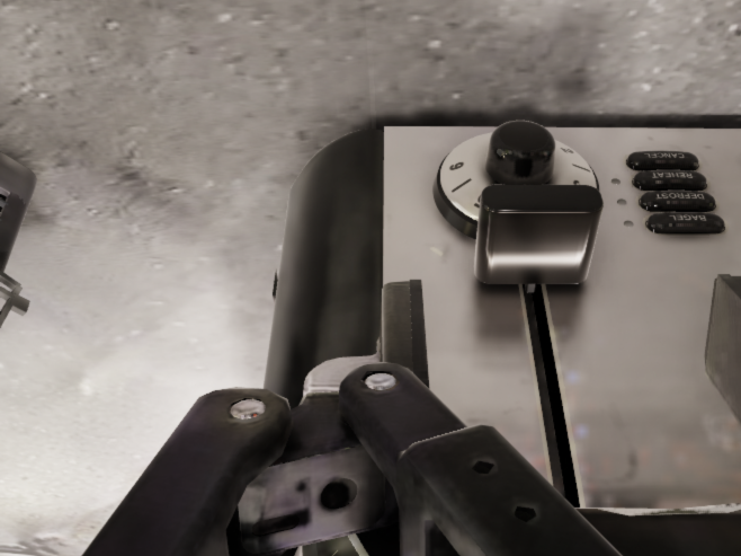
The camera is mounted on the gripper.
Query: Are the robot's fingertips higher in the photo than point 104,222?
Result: No.
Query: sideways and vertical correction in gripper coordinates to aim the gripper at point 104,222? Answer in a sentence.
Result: Aligning the claw with point 104,222 in gripper coordinates takes 147 millimeters to the left and 35 millimeters down.
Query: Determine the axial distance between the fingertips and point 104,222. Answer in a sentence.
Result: Along the tool axis, point 104,222 sits beyond the tool tip by 162 millimeters.
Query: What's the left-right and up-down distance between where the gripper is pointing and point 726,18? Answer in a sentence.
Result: For the TCP to aim directly at point 726,18, the required in-plane correction is 76 millimeters to the right and 45 millimeters up.
